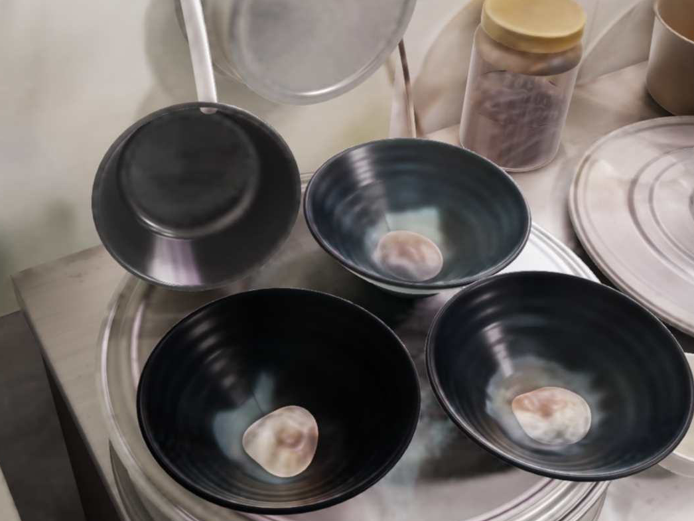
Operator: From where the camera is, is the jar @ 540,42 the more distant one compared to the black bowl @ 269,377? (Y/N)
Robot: Y
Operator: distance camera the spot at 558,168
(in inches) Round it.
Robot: Roughly 42 in from the viewpoint.
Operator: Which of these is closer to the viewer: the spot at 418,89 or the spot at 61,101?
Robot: The spot at 61,101, it seems.
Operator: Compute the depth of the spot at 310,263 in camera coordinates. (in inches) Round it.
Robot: 32 in from the camera.
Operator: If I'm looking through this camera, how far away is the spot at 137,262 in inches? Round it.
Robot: 29 in or so.
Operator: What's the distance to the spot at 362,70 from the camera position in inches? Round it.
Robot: It's roughly 35 in from the lens.
